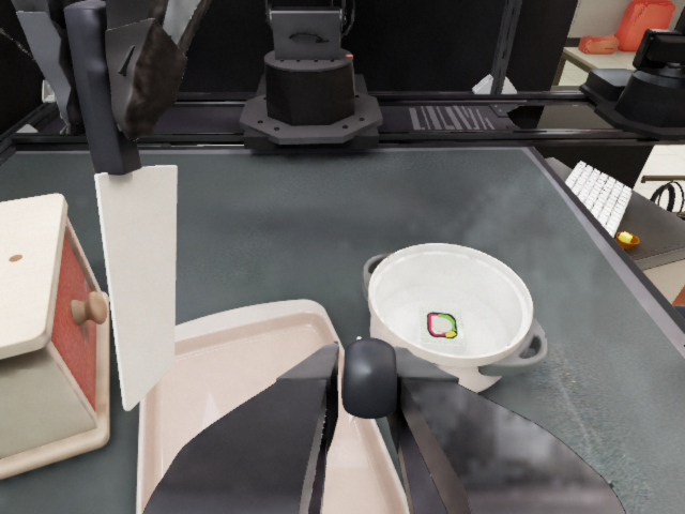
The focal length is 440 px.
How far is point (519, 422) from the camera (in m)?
0.080
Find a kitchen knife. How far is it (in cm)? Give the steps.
Pixel: (358, 375)
Opposite edges: (369, 337), (369, 418)
Size in pixels = 418 - 337 = 81 px
Real size ~ 1.8 cm
Depth = focal length * real size / size in pixels = 440 * 1.8 / 81 = 9.8 cm
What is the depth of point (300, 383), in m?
0.100
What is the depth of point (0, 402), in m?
0.246
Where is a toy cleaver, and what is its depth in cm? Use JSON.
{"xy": [139, 334], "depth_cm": 17.8}
